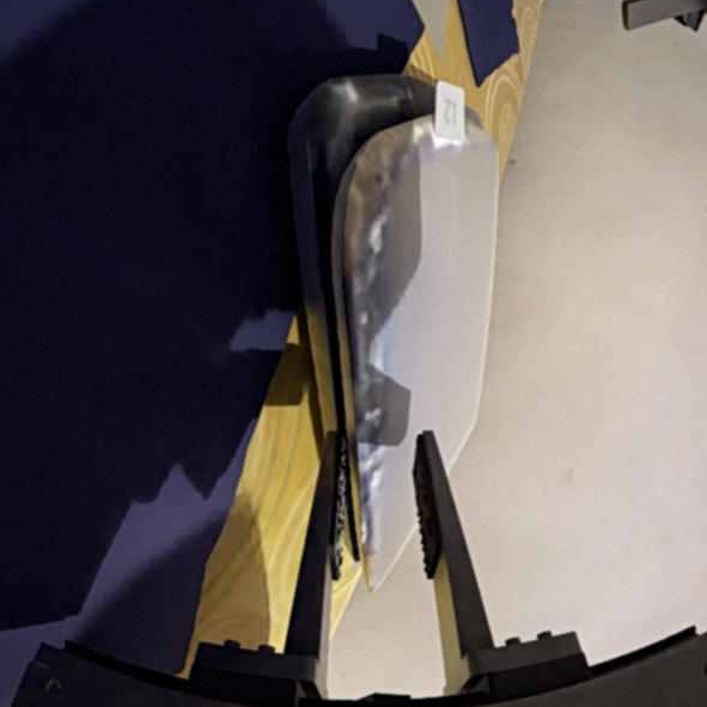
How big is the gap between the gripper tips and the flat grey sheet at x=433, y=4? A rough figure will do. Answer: About 0.22 metres straight-line.
